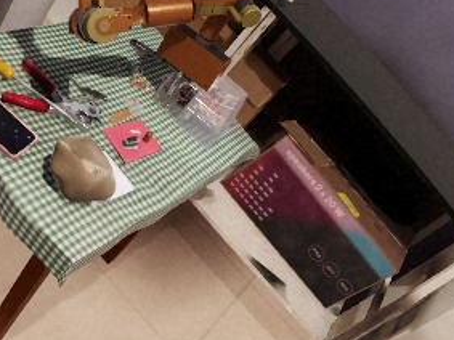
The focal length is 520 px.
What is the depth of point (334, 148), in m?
1.93
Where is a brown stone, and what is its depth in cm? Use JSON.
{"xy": [97, 178], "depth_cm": 84.4}
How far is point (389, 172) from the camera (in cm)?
184.1
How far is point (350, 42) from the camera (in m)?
1.74
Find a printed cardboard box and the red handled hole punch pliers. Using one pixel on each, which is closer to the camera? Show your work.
Printed cardboard box: at (287, 178), depth ~ 179.7 cm
Red handled hole punch pliers: at (36, 105), depth ~ 91.1 cm
Compare the depths: 91.1 < 179.7
Closer to the camera: red handled hole punch pliers
